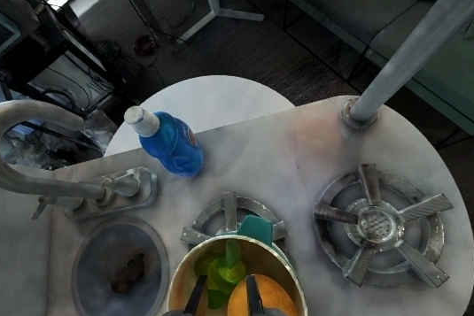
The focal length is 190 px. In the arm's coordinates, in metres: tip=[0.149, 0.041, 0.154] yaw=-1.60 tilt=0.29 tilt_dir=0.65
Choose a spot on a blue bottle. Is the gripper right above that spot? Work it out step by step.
Blue bottle: at (182, 143)
Where the gripper would land: (245, 254)
Error right in the image ≈ -0.066 m
Error up in the image ≈ 0.127 m
Image right, in the arm's axes = (cos(yaw), sin(yaw)) = (cos(-1.60), sin(-1.60)) = (-0.029, -1.000)
Image up, in the arm's axes = (-sin(yaw), cos(yaw)) = (1.000, -0.029)
Move = error right · image right + error up · image up = -0.066 · (-0.029, -1.000) + 0.127 · (1.000, -0.029) = (0.129, 0.062) m
Target = tip + move = (0.149, 0.041) + (0.129, 0.062) = (0.278, 0.103) m
Length of the move = √(0.129² + 0.062²) = 0.143 m
Lined up (within 0.02 m)? 0.143 ≥ 0.02, so no
